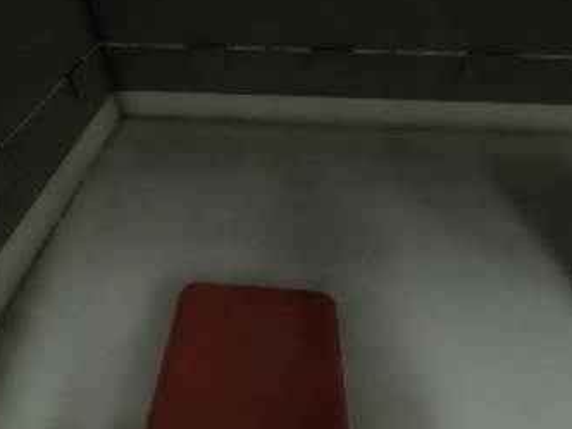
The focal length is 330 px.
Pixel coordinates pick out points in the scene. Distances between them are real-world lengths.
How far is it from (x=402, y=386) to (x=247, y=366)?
0.245ft

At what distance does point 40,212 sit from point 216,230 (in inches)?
3.85

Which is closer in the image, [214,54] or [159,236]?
[159,236]

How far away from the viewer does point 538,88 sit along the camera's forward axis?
269 millimetres

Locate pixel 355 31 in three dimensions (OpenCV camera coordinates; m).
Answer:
(0.043, -0.125, 0.227)

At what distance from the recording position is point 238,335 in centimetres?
11.5

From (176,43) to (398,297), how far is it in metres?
0.22

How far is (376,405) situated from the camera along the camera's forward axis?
13.9 cm

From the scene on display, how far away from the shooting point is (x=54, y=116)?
17.2 cm

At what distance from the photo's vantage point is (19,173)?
0.484 ft

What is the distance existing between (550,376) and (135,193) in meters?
0.23

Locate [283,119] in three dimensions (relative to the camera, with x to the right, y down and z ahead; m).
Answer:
(-0.008, -0.080, 0.273)

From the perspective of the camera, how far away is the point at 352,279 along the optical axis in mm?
178

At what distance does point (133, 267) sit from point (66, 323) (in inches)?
1.54

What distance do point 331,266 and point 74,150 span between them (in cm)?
17.7

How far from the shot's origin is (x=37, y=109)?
0.16 m

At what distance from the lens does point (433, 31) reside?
0.761 feet

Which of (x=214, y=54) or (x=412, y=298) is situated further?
(x=214, y=54)

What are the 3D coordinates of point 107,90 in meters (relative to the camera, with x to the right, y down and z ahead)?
(-0.143, -0.096, 0.235)

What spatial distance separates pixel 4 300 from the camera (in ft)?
0.46
